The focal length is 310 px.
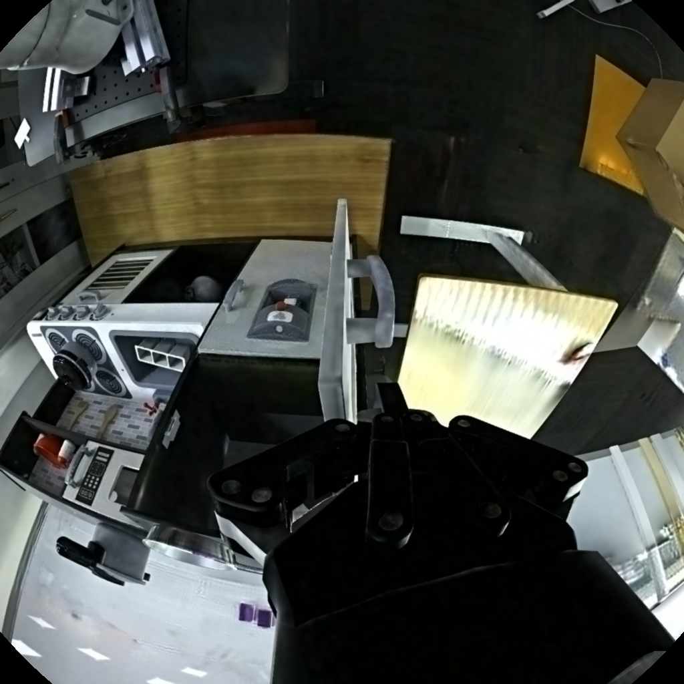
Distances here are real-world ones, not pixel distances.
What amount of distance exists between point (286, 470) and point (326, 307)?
86mm

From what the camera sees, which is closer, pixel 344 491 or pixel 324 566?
pixel 324 566

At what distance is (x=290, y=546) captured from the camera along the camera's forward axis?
6.0 centimetres

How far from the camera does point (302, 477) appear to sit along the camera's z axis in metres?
0.095

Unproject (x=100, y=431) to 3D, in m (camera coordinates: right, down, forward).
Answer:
(-0.651, 0.240, 0.631)

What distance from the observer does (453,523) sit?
0.065 meters

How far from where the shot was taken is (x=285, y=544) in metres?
0.061

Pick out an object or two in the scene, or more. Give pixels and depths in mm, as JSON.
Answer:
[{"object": "silver frying pan", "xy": [190, 542], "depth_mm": 258}, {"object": "grey compartment container", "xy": [157, 353], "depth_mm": 649}, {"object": "light grey door", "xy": [332, 393], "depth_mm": 116}]

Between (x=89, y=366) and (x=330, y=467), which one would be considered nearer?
(x=330, y=467)

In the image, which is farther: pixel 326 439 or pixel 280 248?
pixel 280 248

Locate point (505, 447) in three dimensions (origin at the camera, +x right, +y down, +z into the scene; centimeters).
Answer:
(5.9, 3.8, 9.6)

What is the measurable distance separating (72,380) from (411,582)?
0.866m

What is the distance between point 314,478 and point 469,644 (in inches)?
3.68

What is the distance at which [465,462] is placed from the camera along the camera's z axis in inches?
3.24

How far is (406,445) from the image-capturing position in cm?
9.2

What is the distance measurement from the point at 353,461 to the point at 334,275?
0.350ft

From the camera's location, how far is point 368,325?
0.554 feet

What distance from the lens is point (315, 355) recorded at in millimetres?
511
